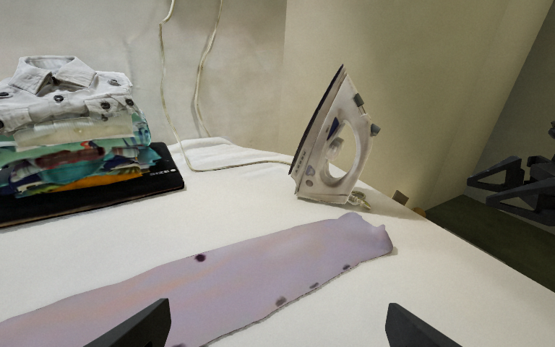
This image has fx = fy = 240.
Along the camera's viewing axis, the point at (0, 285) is 29.6 cm out.
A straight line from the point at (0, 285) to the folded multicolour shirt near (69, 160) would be 19.8 cm long.
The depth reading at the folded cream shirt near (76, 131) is 40.4 cm.
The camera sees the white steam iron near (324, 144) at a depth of 44.1 cm.
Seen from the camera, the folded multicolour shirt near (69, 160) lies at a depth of 41.3 cm.
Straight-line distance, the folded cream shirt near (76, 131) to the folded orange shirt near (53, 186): 11.0 cm.
